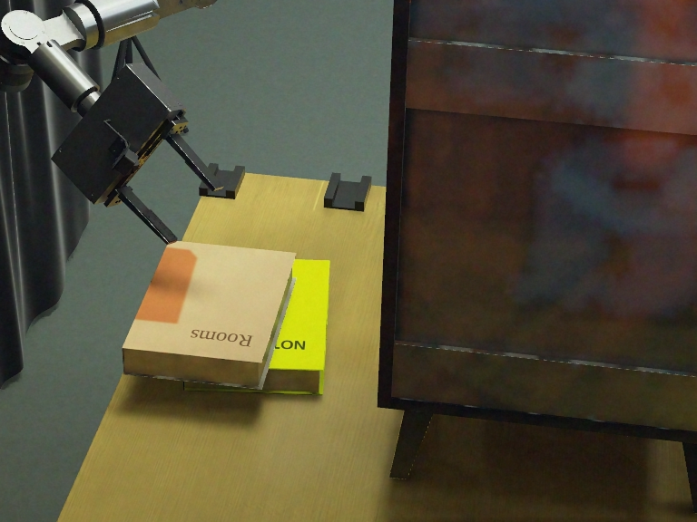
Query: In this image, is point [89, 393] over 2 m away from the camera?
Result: Yes.
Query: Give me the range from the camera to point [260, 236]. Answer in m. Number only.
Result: 2.35
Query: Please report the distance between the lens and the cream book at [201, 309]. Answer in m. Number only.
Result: 2.06
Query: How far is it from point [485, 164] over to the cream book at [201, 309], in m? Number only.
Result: 0.53
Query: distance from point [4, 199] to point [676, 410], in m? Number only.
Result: 1.67
